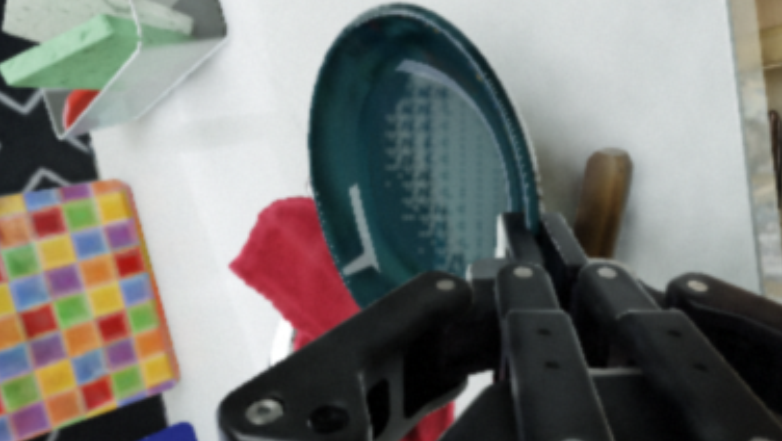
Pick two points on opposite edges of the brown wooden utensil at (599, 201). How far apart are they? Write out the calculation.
Real size ~ 1.8 cm
Opposite edges: (578, 197), (627, 207)
Apparent size = sqrt((627 - 578)**2 + (207 - 197)**2) = 50 px
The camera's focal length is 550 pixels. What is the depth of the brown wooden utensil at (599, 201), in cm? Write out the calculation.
Distance = focal length * real size / apparent size = 550 * 1.8 / 50 = 19.8 cm
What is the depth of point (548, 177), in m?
0.23
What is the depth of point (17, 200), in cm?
51.5
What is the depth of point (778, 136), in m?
0.32
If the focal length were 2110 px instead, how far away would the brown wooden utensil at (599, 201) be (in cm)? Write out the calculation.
Distance = focal length * real size / apparent size = 2110 * 1.8 / 50 = 76.0 cm
